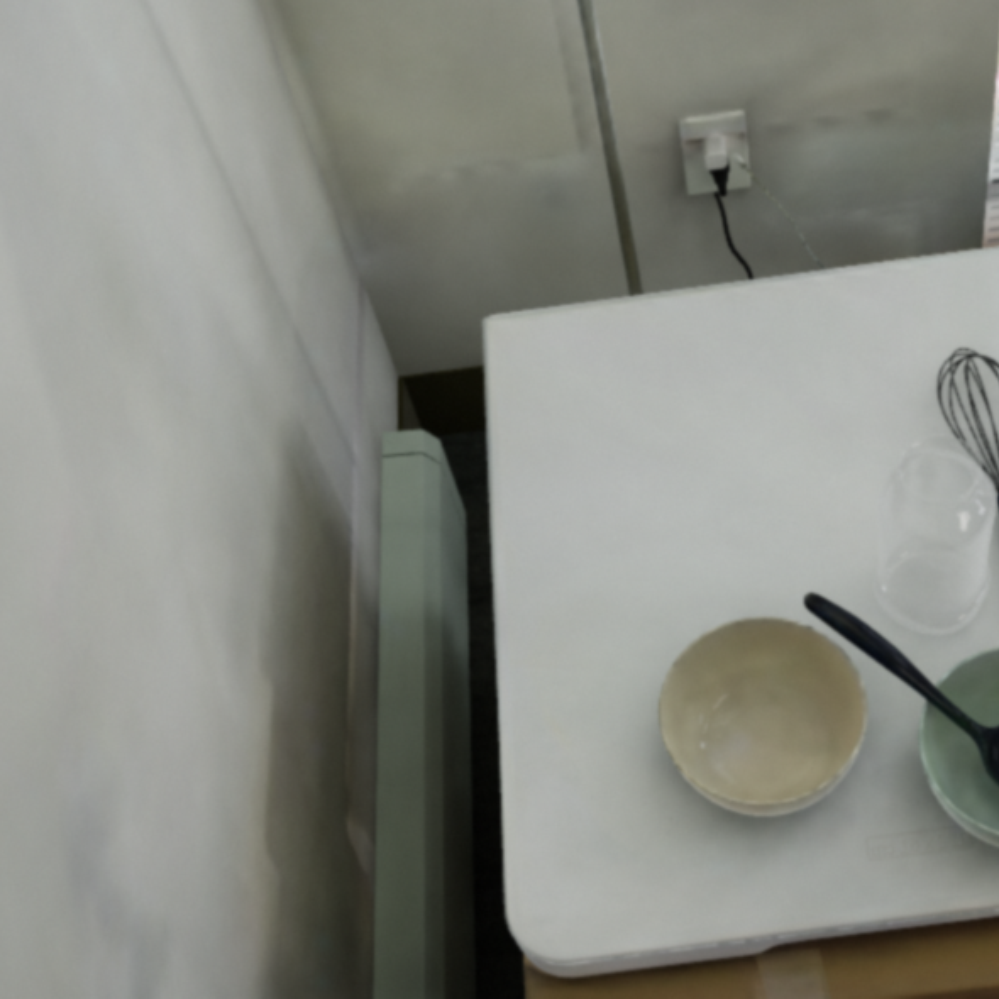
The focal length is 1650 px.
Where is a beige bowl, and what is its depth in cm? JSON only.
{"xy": [764, 742], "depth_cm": 123.7}
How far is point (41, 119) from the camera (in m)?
1.07
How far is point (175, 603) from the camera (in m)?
1.21
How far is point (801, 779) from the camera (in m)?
1.22
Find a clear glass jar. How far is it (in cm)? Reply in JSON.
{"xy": [938, 532], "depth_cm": 116.5}
